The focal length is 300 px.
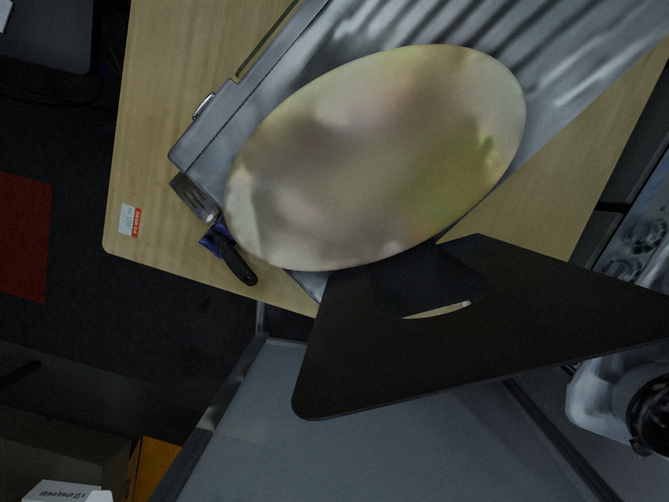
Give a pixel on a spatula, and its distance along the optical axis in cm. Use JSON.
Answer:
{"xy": [223, 245], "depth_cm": 44.9}

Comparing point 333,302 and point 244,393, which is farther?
point 244,393

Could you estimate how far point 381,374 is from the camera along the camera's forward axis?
0.093 meters

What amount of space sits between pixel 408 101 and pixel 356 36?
0.061 metres

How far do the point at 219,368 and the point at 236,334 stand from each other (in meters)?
0.216

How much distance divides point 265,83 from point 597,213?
27.04 inches

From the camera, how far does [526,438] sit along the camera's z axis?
2.994 feet

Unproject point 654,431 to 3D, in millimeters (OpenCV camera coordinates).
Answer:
(455, 256, 421)

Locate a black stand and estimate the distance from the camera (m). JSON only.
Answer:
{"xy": [368, 374], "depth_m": 0.095}

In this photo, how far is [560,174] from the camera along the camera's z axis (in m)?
0.440

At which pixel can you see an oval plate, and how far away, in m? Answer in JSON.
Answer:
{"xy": [410, 146], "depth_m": 0.201}

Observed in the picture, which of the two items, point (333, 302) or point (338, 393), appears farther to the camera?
point (333, 302)

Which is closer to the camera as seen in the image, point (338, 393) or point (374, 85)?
point (338, 393)

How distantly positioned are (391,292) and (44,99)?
1817 mm

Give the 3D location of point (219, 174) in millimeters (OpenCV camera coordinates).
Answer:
(-89, -59, 230)

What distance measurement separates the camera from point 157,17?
442 millimetres

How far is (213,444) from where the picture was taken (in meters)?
0.770

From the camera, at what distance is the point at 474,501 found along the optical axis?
2.299 feet

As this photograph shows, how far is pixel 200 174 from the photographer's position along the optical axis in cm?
23.1

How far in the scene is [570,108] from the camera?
204 mm
